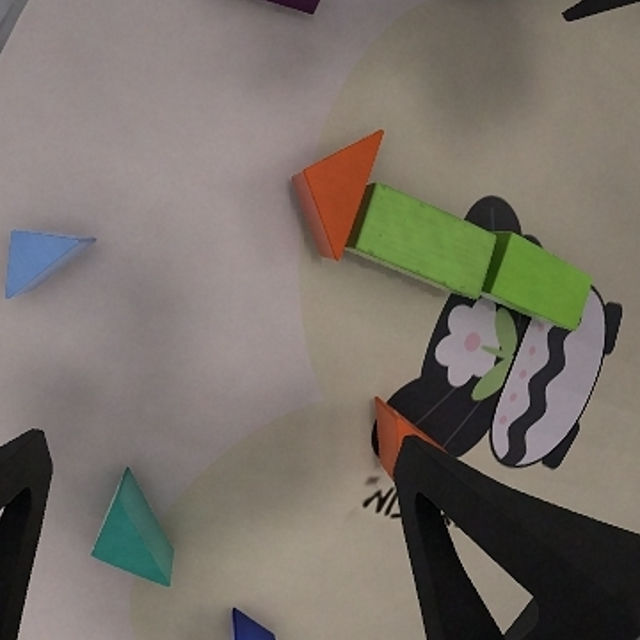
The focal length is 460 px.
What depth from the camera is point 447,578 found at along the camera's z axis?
9.2 cm

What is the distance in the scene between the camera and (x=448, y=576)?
9.3 centimetres

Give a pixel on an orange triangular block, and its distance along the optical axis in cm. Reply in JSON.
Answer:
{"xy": [345, 171], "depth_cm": 16.6}

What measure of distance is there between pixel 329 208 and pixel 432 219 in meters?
0.04

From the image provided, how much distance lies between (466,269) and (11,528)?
0.18 meters

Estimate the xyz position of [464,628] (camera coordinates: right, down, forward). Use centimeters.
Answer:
(3.4, 6.8, 8.5)

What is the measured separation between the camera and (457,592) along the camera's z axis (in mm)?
90

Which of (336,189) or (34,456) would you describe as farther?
(336,189)

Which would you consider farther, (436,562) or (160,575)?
(160,575)

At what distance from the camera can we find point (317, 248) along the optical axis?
0.20m

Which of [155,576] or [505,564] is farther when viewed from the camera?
[155,576]

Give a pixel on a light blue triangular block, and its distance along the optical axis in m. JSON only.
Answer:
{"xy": [32, 248], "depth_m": 0.145}

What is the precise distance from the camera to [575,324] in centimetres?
20.6

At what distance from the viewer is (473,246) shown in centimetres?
18.4

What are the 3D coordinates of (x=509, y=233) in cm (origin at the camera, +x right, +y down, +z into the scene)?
(8.4, -3.4, 19.0)

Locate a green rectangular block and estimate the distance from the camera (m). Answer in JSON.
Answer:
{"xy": [541, 287], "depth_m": 0.197}

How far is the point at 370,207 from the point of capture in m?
0.17

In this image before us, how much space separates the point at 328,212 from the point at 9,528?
0.14m

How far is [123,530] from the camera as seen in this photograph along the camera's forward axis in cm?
17.4

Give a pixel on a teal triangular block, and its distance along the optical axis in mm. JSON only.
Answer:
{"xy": [127, 544], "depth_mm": 176}

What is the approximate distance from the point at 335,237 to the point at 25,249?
0.12m
